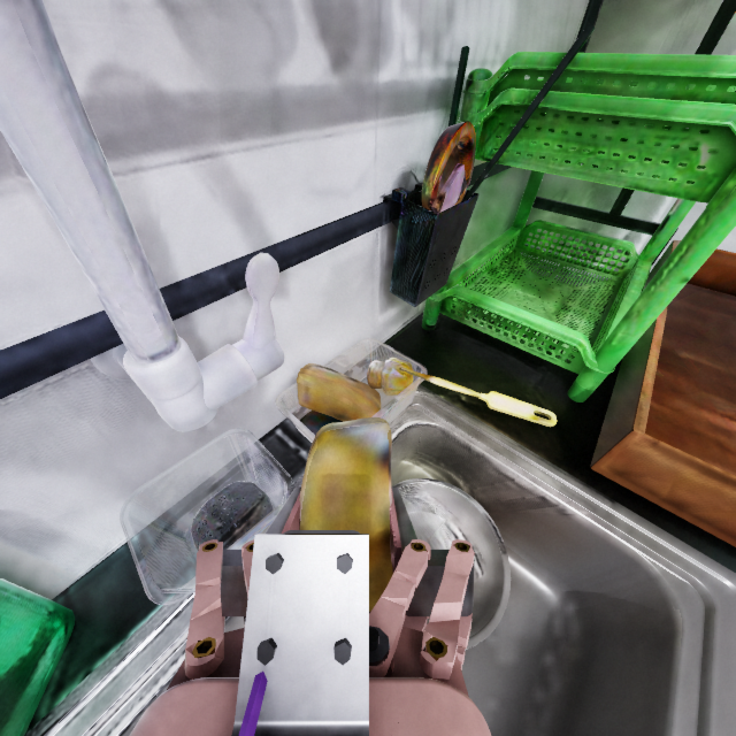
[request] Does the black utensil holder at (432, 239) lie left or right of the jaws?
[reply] Right.
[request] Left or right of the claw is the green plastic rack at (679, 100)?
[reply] Right.
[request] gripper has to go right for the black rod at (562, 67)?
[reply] Yes.
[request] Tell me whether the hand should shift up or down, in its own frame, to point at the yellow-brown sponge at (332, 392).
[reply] Up.
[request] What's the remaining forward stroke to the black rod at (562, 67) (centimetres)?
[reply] 9.2 centimetres.
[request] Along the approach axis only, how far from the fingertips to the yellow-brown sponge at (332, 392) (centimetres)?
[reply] 15.9 centimetres.
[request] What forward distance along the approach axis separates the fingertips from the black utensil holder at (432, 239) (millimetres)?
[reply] 152 millimetres.
